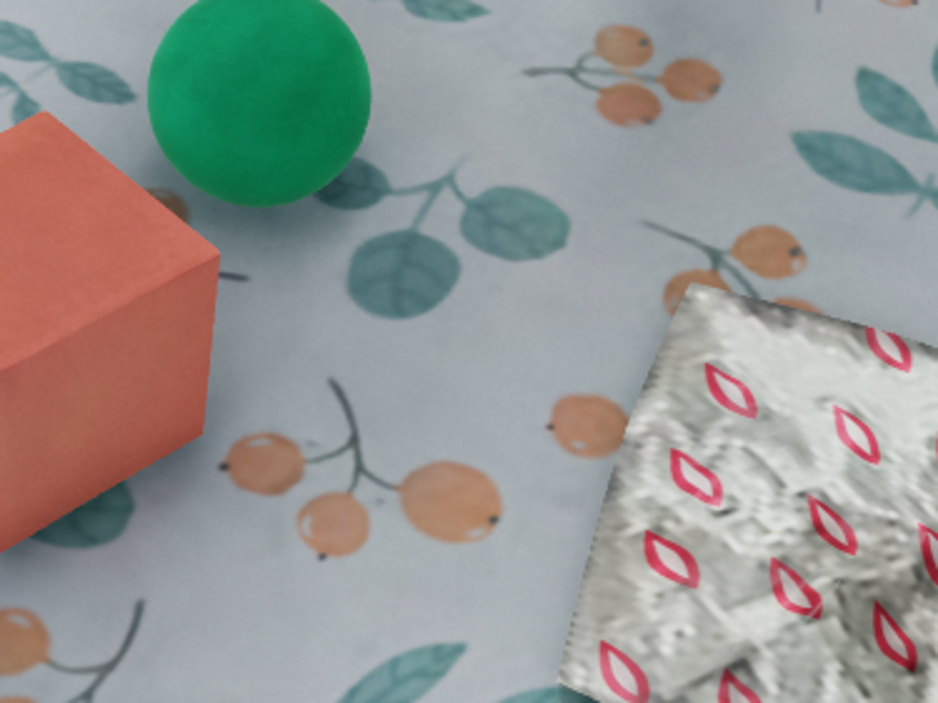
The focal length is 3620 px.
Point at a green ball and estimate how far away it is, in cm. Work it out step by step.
Location: (221, 113)
Edges: (147, 95), (372, 95)
Apparent size = 372 - 147 = 225 px
Real size ≈ 6.2 cm
Distance from the camera = focal length · real size / apparent size = 3620 · 6.2 / 225 = 99.8 cm
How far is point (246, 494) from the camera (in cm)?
94.0
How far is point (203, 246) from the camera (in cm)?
91.0
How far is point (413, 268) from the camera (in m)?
1.01
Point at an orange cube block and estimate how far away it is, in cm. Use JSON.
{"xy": [58, 321], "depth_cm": 88.8}
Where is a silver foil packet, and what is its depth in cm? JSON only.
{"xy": [789, 491], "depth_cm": 93.9}
